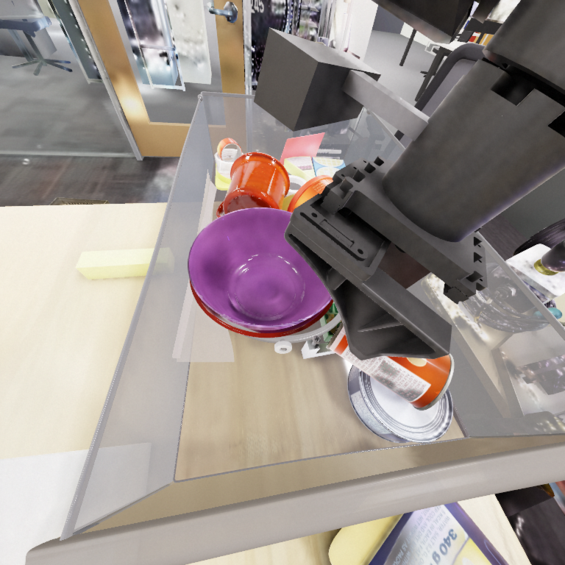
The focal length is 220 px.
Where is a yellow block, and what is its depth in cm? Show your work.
Position in the image: (140, 263)
Edges: (114, 250), (116, 277)
Size in the image = sqrt((116 - 114)^2 + (277 - 250)^2) = 27 px
Actual size: about 3.4 cm
Distance = focal length * actual size / size in the image = 220 * 3.4 / 27 = 27.7 cm
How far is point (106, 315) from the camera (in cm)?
24.9
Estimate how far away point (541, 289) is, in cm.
32.0
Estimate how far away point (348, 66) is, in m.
0.106
